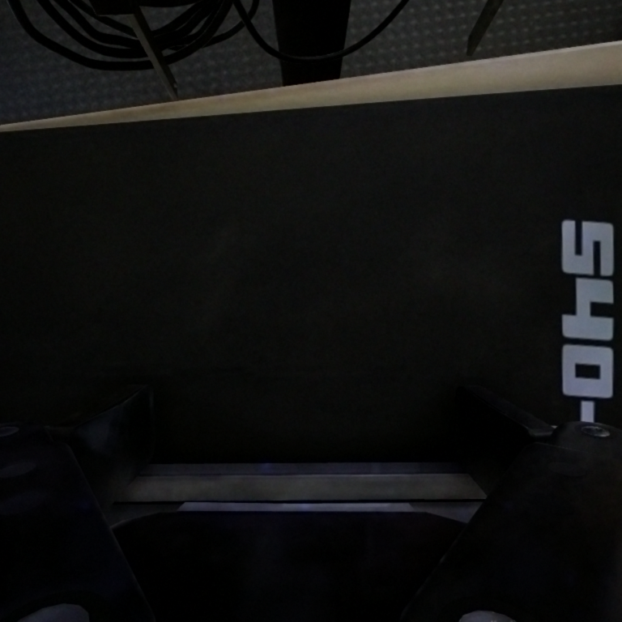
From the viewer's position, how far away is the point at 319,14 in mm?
406

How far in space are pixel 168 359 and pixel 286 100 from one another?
0.09 meters

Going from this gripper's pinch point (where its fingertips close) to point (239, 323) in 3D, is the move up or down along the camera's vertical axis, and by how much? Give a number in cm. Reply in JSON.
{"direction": "up", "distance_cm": 2.7}

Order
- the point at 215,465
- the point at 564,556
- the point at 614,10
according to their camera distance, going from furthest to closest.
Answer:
the point at 614,10
the point at 215,465
the point at 564,556

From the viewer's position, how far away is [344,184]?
0.11m

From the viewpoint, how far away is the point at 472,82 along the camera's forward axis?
4.55 inches

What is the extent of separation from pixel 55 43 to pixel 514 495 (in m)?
0.36

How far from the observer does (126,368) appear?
0.375ft

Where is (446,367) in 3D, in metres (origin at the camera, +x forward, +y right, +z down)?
(0.115, 0.041, 0.017)

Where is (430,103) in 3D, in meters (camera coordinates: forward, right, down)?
(0.110, 0.035, -0.060)

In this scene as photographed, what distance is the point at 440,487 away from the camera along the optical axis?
0.10 meters

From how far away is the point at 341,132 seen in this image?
111 millimetres

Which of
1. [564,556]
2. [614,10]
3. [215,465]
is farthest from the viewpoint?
[614,10]

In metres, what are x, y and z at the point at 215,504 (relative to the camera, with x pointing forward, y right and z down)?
(0.049, -0.012, 0.025)

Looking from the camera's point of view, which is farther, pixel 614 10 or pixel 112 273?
pixel 614 10

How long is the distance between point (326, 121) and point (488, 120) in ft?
0.15

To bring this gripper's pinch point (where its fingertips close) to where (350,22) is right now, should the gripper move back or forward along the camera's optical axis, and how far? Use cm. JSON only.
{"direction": "forward", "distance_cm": 72.4}

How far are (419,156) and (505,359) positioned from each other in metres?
0.07

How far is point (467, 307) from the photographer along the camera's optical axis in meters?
0.11

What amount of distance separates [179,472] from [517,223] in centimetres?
11.8

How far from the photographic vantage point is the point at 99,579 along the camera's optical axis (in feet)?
0.09

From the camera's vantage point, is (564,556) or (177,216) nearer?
(564,556)

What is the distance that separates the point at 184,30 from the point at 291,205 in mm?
301

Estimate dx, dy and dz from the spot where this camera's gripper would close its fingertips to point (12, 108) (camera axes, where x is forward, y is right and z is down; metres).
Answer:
(0.730, -0.668, -0.486)

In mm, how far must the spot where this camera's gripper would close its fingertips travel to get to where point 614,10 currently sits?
1215

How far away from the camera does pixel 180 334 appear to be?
0.374 feet

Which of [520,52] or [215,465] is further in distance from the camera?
[520,52]
